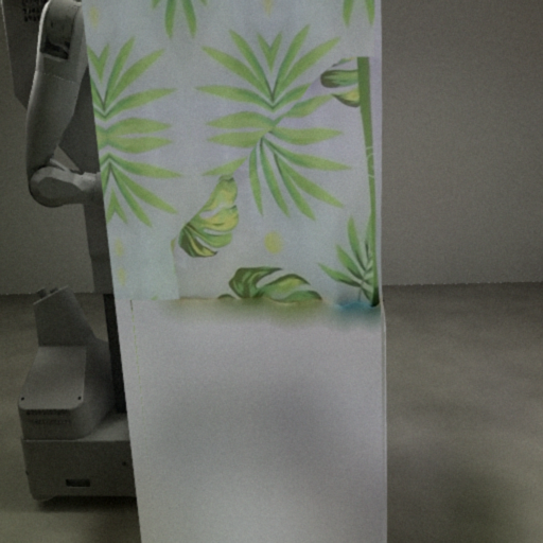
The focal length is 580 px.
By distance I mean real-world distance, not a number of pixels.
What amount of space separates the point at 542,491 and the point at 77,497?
4.814ft

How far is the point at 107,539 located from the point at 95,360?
0.55 metres

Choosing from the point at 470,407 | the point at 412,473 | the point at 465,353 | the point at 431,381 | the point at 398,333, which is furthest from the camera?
the point at 398,333

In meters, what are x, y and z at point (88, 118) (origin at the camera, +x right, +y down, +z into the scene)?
(-0.534, -0.448, 1.679)

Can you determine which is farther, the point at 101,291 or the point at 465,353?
the point at 465,353

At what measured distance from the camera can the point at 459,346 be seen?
3.04 metres

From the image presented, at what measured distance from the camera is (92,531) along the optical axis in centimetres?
169.1

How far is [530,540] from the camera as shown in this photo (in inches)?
61.65

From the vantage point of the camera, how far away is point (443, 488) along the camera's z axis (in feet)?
5.96

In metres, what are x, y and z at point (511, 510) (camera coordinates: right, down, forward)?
(0.707, 0.704, 1.693)

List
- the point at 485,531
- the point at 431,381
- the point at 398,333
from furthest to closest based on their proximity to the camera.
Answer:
the point at 398,333 → the point at 431,381 → the point at 485,531

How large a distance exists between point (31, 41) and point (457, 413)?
1998 mm

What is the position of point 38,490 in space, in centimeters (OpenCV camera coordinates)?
(-72.3, 68.0, 178.5)

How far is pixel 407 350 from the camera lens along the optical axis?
9.883ft

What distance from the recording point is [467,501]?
1747mm

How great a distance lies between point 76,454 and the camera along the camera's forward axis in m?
1.75

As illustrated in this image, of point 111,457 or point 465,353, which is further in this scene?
point 465,353

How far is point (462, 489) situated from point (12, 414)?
1860 mm

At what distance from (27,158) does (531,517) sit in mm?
1738

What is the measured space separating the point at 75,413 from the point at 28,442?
0.18m

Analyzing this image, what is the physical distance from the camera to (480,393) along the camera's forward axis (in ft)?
8.09

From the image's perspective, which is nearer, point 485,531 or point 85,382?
point 485,531

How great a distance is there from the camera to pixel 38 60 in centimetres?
148.4
